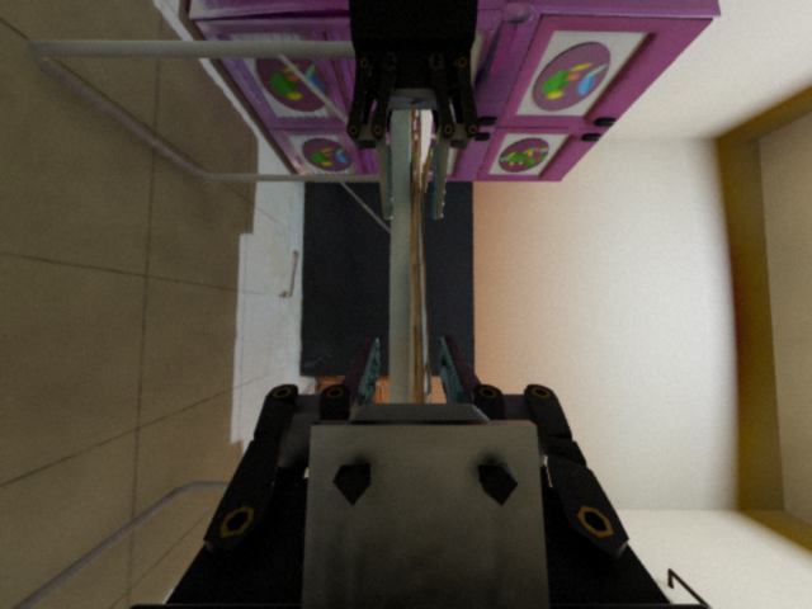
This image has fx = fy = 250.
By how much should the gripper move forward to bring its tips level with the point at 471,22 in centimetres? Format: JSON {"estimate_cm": 8.0}
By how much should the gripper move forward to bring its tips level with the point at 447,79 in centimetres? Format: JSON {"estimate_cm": 8.8}
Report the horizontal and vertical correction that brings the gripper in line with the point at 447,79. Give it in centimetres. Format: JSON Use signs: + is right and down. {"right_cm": 3.1, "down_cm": -19.4}
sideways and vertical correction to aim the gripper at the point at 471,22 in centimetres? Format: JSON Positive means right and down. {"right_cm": 4.5, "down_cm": -22.4}
